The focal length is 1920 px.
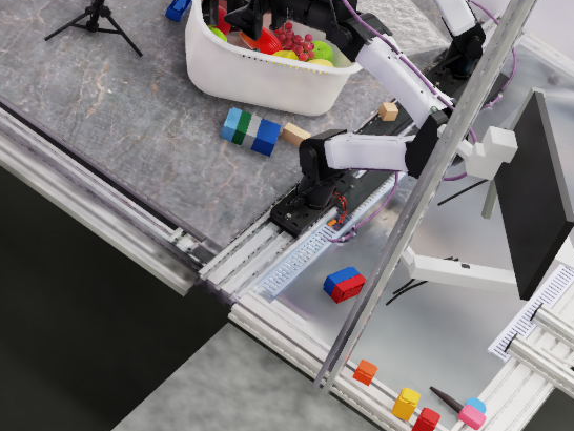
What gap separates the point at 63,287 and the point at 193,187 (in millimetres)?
886

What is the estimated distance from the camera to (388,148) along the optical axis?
3.340 metres

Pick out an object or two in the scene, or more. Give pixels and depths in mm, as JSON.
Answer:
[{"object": "black tripod", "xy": [97, 4], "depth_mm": 3676}, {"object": "red toy brick", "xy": [345, 292], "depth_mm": 3388}]

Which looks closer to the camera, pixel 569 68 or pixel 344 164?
pixel 344 164

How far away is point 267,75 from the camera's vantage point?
3650 mm

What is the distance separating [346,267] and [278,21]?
460 millimetres

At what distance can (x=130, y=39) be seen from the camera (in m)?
3.750

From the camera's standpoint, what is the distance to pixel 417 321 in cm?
343.4

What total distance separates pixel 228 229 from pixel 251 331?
0.227m

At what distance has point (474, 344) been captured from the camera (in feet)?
11.285

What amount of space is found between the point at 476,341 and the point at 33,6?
3.538 feet

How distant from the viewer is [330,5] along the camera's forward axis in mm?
3314

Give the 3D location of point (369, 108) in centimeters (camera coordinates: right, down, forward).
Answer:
(16.5, -21.3, 384.3)

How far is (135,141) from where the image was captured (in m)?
3.534

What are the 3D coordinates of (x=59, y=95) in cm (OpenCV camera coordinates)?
(-42.2, -22.3, 355.8)

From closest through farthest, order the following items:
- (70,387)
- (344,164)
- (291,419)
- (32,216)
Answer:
(291,419) < (344,164) < (70,387) < (32,216)

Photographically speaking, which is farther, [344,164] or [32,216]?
[32,216]

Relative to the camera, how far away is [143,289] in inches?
172.02
